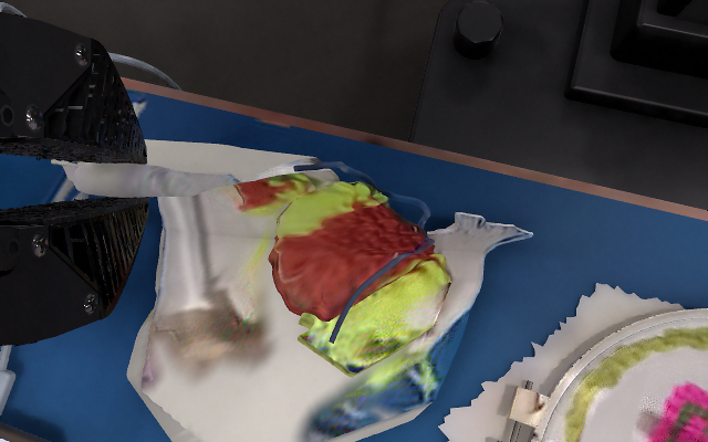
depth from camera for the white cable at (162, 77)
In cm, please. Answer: 32.0
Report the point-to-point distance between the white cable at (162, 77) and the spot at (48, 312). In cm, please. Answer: 21.4
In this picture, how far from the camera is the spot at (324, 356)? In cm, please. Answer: 27.3
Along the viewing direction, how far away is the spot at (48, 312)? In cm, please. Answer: 13.0
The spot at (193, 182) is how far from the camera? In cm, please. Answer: 19.7
